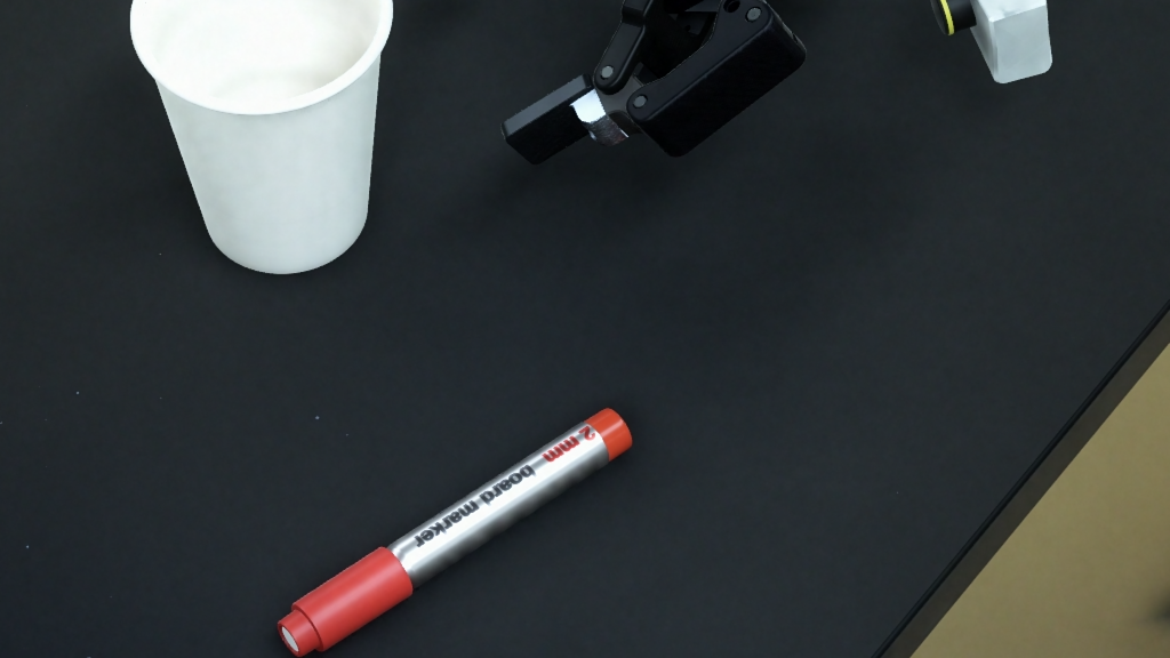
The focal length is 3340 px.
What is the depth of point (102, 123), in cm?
124.7
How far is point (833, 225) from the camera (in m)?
1.215
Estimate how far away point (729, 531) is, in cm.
113.6
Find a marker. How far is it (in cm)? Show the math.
Position in the image: (474, 523)
Edge pixels: (403, 566), (624, 422)
Size in the image = sqrt((624 - 403)^2 + (566 - 422)^2) = 264 px
Actual size: about 9.4 cm
Distance = focal length * actual size / size in the image = 3340 * 9.4 / 264 = 118.9 cm
